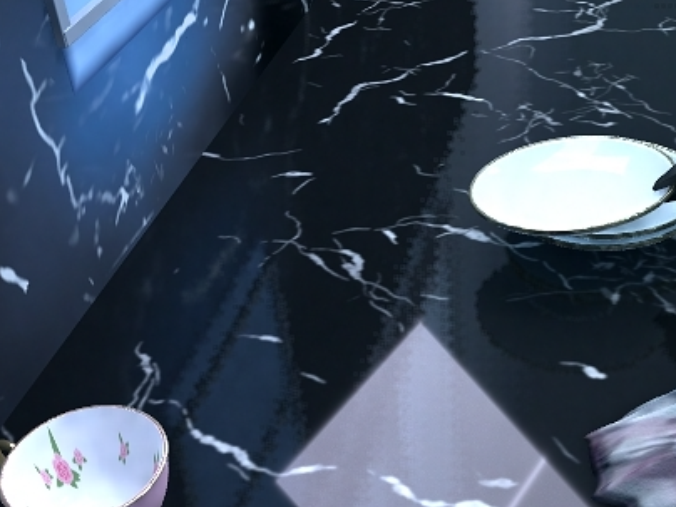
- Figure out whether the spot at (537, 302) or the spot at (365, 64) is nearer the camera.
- the spot at (537, 302)
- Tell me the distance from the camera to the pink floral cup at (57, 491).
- 0.62 m
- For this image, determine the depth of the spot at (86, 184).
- 0.81 m
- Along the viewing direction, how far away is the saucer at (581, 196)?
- 0.78 m
